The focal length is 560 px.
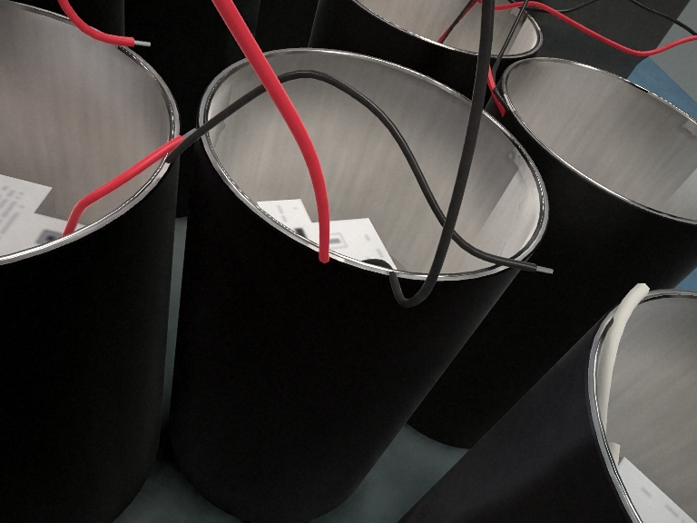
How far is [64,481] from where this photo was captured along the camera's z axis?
6.22 inches

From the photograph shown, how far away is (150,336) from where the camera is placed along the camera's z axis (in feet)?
0.490

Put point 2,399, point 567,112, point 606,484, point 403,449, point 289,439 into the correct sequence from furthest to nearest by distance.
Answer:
point 403,449
point 567,112
point 289,439
point 2,399
point 606,484

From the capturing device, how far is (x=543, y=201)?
0.148m

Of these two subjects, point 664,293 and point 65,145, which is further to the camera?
point 65,145

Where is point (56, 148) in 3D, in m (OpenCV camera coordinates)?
(-0.091, -0.035, 0.174)

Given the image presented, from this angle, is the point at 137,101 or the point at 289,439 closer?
the point at 137,101

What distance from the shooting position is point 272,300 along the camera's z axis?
0.128m

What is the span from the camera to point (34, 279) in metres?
0.097

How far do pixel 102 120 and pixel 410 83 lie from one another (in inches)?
3.76

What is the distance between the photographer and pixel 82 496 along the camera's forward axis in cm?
17.2

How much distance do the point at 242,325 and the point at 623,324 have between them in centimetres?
8.9

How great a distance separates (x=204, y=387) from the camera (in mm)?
172

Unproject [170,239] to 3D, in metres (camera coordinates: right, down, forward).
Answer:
(-0.044, -0.006, 0.138)

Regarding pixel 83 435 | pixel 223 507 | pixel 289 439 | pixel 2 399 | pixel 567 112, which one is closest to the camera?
pixel 2 399

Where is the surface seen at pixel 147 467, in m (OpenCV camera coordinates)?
(-0.077, 0.079, 0.214)

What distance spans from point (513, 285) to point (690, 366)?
0.192ft

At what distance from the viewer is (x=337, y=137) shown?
198mm

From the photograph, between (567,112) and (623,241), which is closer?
(623,241)

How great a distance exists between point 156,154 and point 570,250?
12.8 centimetres

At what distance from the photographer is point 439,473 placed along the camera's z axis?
10.23 inches

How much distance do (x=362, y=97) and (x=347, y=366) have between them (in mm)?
67

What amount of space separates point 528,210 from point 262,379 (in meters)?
0.087
